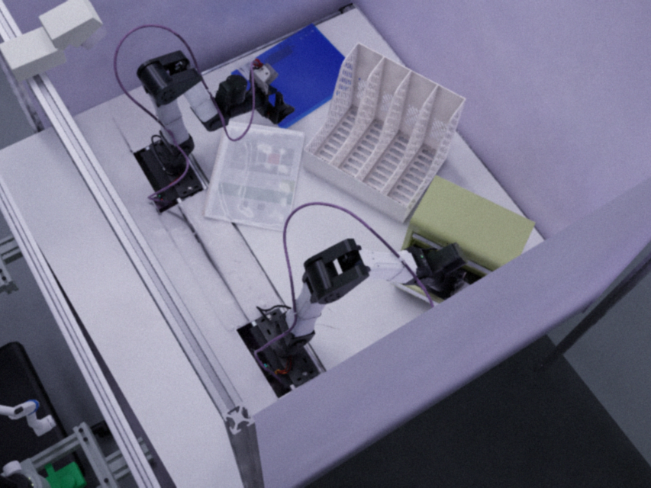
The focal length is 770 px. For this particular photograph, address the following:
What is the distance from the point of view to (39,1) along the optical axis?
183.1 cm

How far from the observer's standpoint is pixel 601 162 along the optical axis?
1.76m

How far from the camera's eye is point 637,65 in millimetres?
1526

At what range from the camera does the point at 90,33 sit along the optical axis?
3.668 feet

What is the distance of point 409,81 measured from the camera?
2.05m

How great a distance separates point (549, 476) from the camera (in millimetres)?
2587

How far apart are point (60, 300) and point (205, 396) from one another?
455 millimetres

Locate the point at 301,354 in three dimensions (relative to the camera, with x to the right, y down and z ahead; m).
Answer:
(-0.061, 0.279, 1.928)

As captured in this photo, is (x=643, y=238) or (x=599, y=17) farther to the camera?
(x=643, y=238)

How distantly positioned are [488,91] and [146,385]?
3.811 feet

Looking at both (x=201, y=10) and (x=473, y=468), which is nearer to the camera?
(x=201, y=10)

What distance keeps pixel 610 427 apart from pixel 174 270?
163.9 centimetres

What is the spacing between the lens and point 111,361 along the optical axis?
1.90 m

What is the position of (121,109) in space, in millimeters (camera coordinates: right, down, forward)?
(-590, -390, 2230)

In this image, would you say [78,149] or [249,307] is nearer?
[78,149]

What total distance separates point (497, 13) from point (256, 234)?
83.8cm

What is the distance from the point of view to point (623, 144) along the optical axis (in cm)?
167.1
